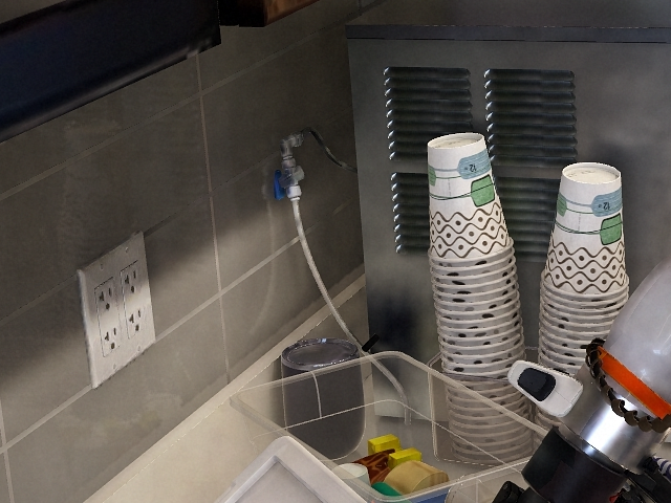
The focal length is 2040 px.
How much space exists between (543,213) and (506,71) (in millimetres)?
153

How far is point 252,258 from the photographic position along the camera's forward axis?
2129 mm

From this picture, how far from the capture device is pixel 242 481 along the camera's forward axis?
189.9 cm

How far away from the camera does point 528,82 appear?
207.3cm

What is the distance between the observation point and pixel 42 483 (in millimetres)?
1778

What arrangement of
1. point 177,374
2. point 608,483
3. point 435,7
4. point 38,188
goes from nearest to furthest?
point 608,483
point 38,188
point 177,374
point 435,7

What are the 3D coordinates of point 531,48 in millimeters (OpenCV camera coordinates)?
(198, -205, 2055)

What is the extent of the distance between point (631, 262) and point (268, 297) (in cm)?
38.6

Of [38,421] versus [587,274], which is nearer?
[38,421]

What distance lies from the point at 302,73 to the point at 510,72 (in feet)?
0.837

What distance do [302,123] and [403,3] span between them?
0.557ft

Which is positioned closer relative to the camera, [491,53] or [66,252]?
[66,252]

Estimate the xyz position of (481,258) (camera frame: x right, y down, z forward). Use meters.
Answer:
(0.147, 0.007, 2.048)

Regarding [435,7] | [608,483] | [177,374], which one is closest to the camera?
[608,483]

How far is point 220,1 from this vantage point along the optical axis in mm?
1348

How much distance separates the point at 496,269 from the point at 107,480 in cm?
45.7

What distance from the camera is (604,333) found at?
2025 mm

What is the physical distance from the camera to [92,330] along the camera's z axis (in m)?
1.831

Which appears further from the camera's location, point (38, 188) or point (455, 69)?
point (455, 69)

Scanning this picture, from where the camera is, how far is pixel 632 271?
6.848 feet

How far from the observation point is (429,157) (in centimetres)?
205.5

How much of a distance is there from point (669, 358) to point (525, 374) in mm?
120

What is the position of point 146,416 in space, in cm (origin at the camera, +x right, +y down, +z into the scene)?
(-18.0, 15.7, 194.1)
